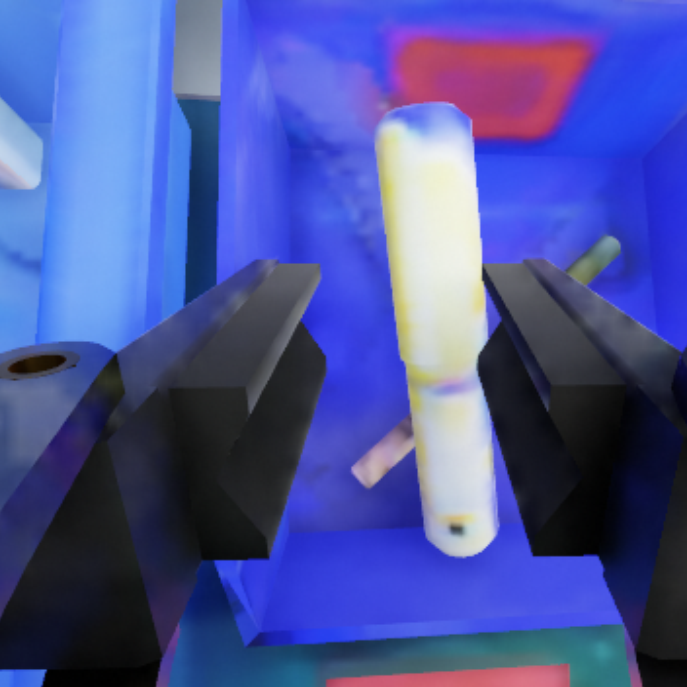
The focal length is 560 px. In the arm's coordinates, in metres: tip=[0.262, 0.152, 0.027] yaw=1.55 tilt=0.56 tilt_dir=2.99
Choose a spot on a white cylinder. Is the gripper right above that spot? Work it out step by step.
White cylinder: pixel (453, 455)
Spot straight below the gripper: (387, 362)
Offset right in the image ≈ 0.015 m
Offset up in the image ≈ -0.026 m
Image right, in the arm's axes = (cos(yaw), sin(yaw)) = (cos(1.55), sin(1.55)) = (0.021, 1.000)
Image up, in the arm's axes = (-sin(yaw), cos(yaw)) = (-1.000, 0.021)
Move = offset right × image right + offset up × image up = 0.015 × (0.021, 1.000) + (-0.026) × (-1.000, 0.021) = (0.026, 0.014) m
Target = tip + move = (0.262, 0.152) + (0.026, 0.014) = (0.288, 0.166) m
Length of the move = √(0.026² + 0.014²) = 0.030 m
Lined up (within 0.02 m)? 0.030 ≥ 0.02, so no
